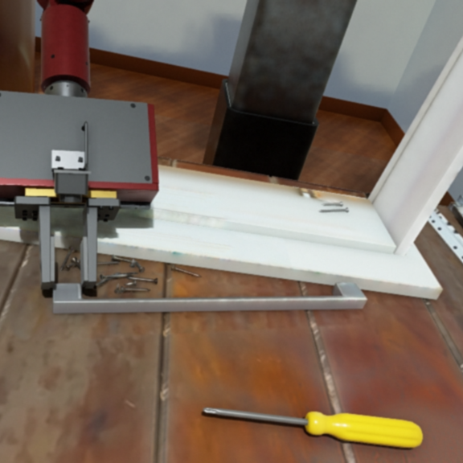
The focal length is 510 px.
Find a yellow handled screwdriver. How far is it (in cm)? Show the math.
Pixel: (399, 433)
Edge pixels: (202, 409), (422, 436)
Size in the image = √((422 - 202)² + (436 - 409)²) = 222 px
Real size ≈ 15.5 cm
Distance = focal length × real size / size in the image = 510 × 15.5 / 222 = 35.6 cm
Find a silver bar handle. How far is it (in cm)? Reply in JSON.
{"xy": [63, 294], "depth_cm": 40.4}
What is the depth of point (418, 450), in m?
0.36
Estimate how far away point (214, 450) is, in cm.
33.5
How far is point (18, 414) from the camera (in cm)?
33.0
